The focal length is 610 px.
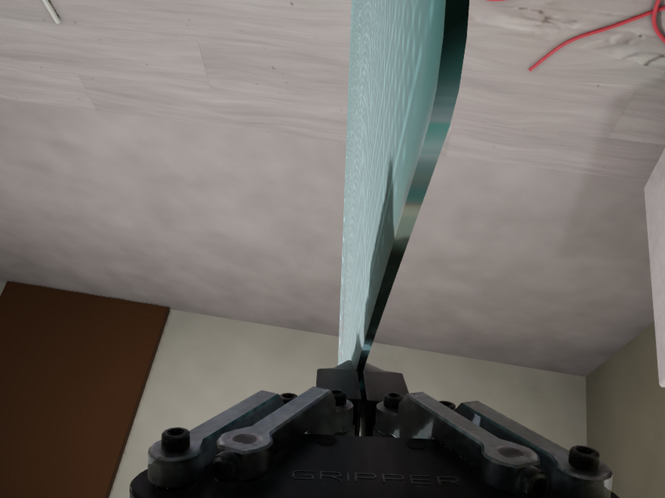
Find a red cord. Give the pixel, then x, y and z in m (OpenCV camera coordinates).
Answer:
[655, 26], at (0.569, -0.392, 1.085)

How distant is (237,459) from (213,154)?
1.64 metres

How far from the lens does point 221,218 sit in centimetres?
200.3

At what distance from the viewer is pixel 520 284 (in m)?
2.04

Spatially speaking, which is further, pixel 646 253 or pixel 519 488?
pixel 646 253

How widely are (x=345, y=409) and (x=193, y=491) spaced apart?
5.4cm

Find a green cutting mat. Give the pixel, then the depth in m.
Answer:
(392, 186), 0.098 m

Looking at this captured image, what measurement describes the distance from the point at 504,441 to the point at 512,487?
0.01 m

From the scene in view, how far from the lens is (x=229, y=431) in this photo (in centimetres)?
12.8

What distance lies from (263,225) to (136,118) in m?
0.55

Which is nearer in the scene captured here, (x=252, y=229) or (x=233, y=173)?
(x=233, y=173)

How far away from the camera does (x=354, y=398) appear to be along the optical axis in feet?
0.56

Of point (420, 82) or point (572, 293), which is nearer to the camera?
point (420, 82)

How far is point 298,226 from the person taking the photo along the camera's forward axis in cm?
195.7

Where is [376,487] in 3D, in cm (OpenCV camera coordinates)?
(0.8, 4.5, 11.7)

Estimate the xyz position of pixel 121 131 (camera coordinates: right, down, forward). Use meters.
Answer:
(-0.576, -0.322, 1.671)

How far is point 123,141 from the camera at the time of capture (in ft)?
5.62

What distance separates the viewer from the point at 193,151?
1695mm

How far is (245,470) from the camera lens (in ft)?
0.38
